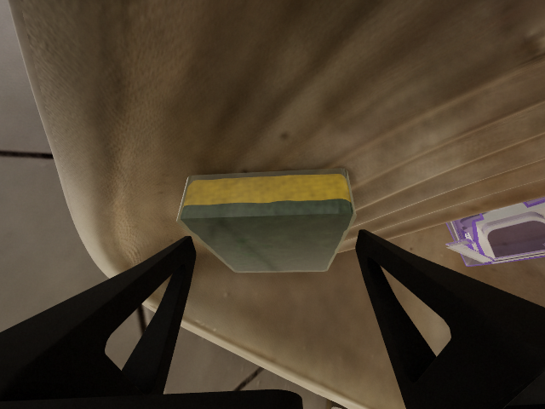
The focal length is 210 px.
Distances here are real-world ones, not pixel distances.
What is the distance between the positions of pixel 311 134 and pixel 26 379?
0.314ft

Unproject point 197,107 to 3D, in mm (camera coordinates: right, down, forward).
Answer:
(-25, -32, 71)

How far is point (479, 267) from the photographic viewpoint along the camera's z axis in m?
0.329

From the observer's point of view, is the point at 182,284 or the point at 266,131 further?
the point at 182,284

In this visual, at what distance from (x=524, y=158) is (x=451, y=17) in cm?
8.6

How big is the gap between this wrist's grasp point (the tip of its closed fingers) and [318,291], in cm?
17.5

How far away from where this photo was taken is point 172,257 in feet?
0.307

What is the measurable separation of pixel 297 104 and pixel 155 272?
3.12 inches

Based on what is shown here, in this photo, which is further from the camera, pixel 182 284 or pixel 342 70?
pixel 182 284

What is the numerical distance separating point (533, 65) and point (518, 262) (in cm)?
38.9

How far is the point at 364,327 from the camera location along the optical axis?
0.923ft

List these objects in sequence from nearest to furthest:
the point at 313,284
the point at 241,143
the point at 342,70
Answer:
the point at 342,70 < the point at 241,143 < the point at 313,284

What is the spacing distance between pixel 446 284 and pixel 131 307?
3.76 inches

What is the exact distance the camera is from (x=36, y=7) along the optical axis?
1.55 inches

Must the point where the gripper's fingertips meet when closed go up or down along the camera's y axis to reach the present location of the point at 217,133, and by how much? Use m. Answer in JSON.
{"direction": "up", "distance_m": 0.047}

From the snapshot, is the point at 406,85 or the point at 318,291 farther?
the point at 318,291

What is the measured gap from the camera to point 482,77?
6.1 cm

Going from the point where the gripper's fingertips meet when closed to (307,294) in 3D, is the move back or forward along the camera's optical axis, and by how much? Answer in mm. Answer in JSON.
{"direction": "forward", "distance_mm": 134}

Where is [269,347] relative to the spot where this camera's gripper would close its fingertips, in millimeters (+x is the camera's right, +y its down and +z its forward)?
(-5, 120, 93)

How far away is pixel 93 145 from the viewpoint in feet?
0.211

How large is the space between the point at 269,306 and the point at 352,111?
202 millimetres

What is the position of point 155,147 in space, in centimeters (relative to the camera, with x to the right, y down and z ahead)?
(-4.4, -2.2, 8.3)

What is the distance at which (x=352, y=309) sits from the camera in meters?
0.280

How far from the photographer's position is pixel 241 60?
0.193ft

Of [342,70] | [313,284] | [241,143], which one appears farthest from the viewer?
[313,284]

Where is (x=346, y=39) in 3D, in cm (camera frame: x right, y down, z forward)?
(1.9, -4.2, 5.5)

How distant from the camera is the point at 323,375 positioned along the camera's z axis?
23.4 cm
